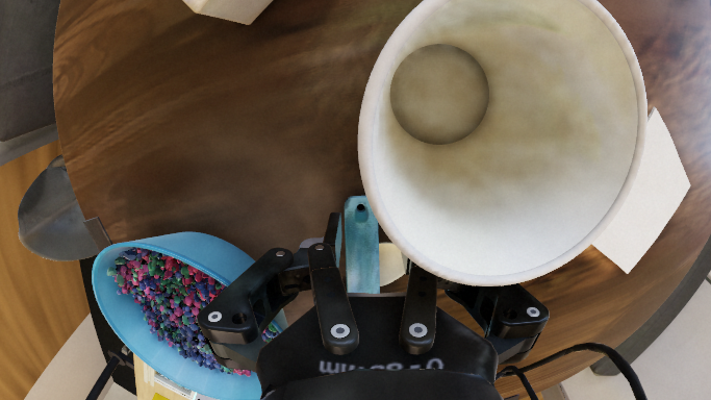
### What up/down adjustment of the end effector, in its own frame, centers it on the spot at pixel (243,167), in cm?
About 3 cm up.

### What movement along the gripper's own three axes takes its tips to the spot at pixel (299,100), in cm?
Head 4 cm left, 8 cm up and 1 cm forward.

### The spot at pixel (243,167) right of the gripper?
No.

### From this vantage point, how far off is the spot at pixel (243,167), in cm?
About 19 cm.

